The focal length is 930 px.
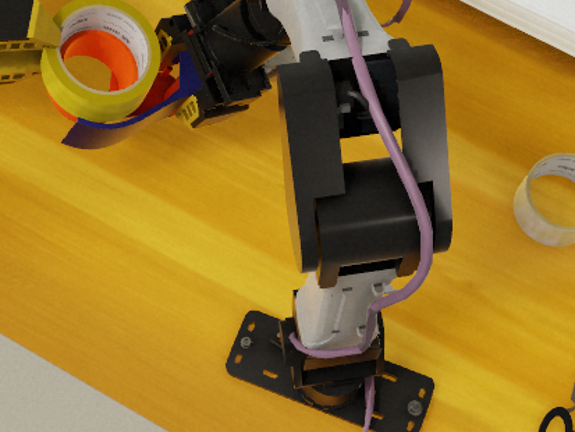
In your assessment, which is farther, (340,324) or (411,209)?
(340,324)

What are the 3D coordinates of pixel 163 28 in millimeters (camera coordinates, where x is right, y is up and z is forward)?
(-113, 169, 853)

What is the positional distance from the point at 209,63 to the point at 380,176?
324 mm

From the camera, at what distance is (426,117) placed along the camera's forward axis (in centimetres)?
52.8

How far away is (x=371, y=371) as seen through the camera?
831mm

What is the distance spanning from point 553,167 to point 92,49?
18.99 inches

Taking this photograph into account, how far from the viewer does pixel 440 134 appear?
1.742 ft

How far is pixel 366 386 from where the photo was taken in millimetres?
875

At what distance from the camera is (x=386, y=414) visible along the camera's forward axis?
0.89 metres

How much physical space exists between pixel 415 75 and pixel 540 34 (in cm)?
44.7

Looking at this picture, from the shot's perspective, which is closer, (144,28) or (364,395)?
(144,28)

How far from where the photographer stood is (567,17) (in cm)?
88.5

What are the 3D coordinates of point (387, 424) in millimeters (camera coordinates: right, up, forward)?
(97, -201, 886)

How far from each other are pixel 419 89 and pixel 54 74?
380 mm

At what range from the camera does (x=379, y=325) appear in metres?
0.80

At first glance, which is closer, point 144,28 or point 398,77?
point 398,77

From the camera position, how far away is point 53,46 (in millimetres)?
788

